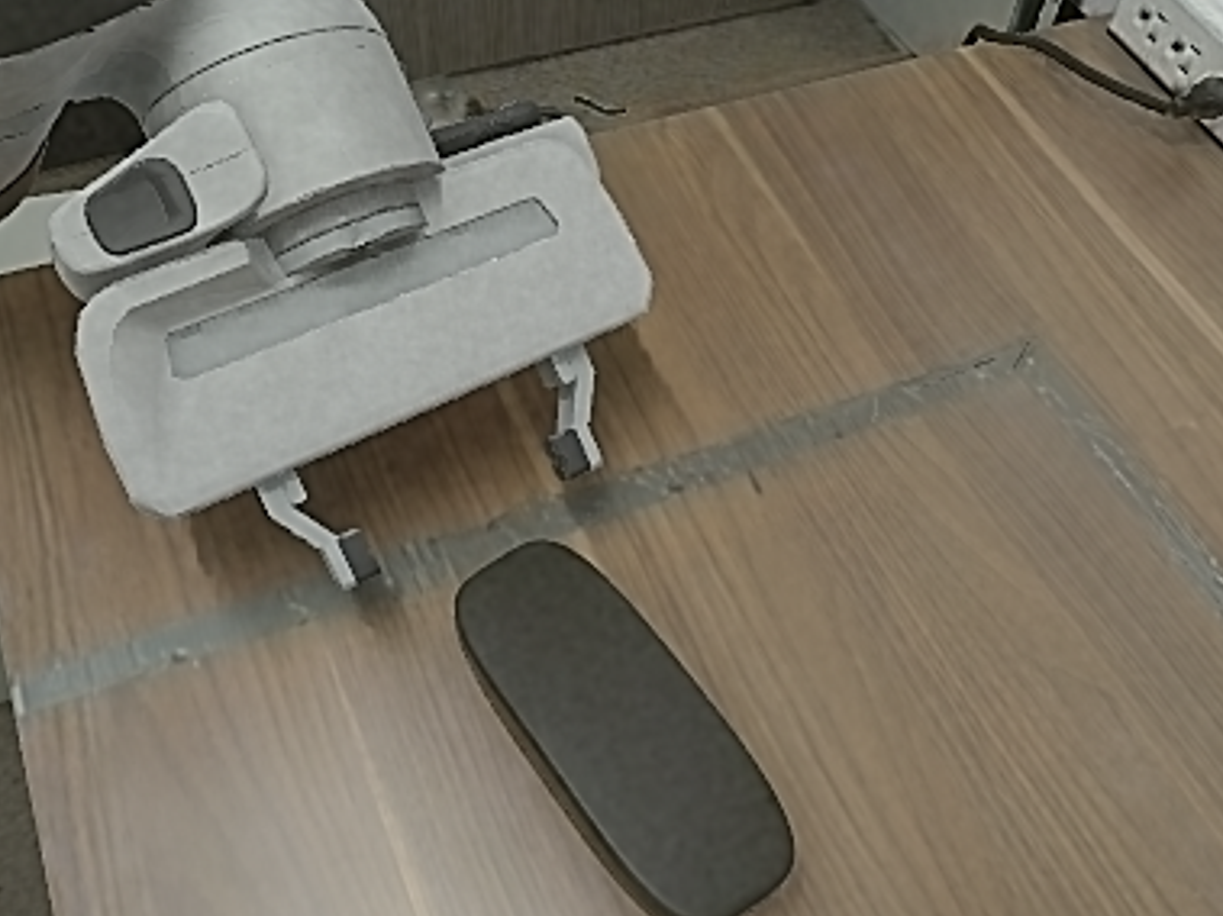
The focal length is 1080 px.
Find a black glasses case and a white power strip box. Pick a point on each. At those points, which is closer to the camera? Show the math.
Black glasses case: pixel (595, 740), depth ≈ 37.2 cm
White power strip box: pixel (1192, 46), depth ≈ 61.4 cm
Comparison: 37.2 < 61.4
Closer to the camera: black glasses case
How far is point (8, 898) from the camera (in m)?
1.161
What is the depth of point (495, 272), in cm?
38.9
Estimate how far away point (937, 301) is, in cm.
54.0
